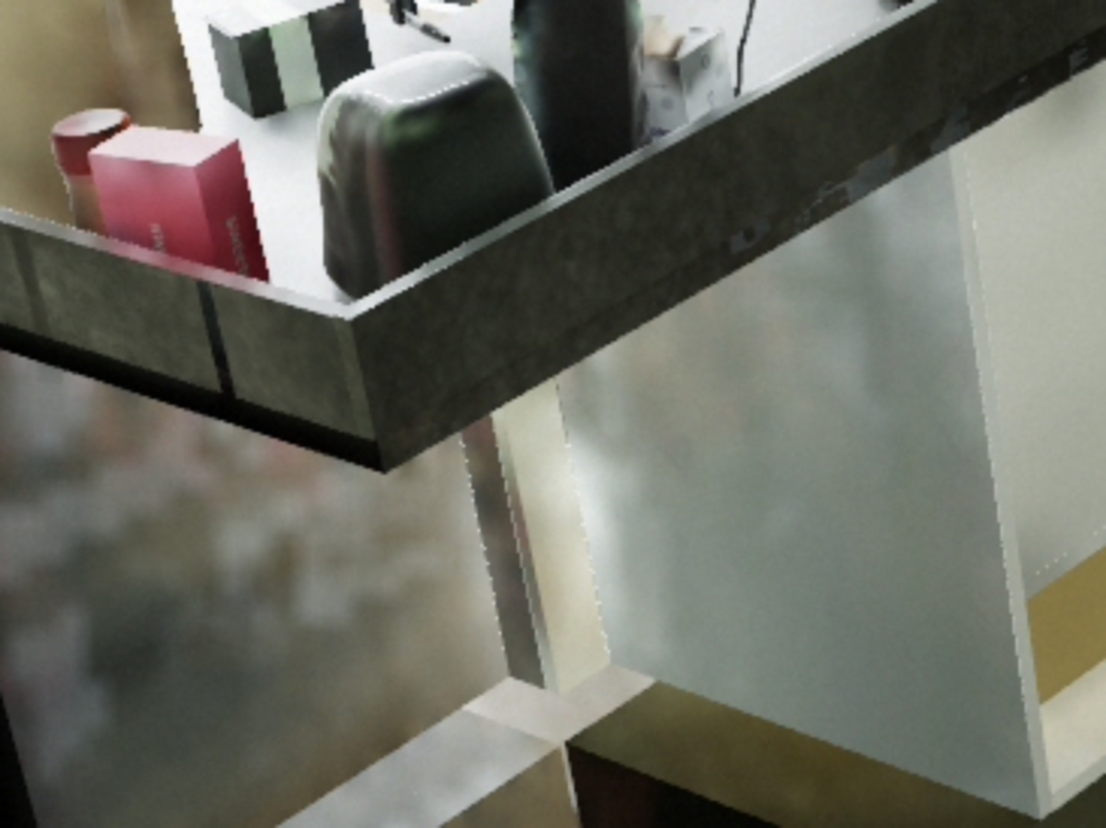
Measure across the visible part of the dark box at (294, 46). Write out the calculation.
Actual size ≈ 15.1 cm
Edge pixels: (218, 71), (365, 24)
Size in pixels = √((365 − 218)² + (71 − 24)²) = 154 px
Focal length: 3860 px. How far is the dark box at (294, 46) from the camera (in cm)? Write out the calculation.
Distance from the camera = focal length × actual size ÷ size in pixels = 3860 × 15.1 ÷ 154 = 378.5 cm
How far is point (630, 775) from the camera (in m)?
3.961
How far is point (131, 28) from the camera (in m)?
3.434
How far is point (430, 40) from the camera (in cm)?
379.4
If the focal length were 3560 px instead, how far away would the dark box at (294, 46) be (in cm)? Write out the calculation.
Distance from the camera = focal length × actual size ÷ size in pixels = 3560 × 15.1 ÷ 154 = 349.1 cm
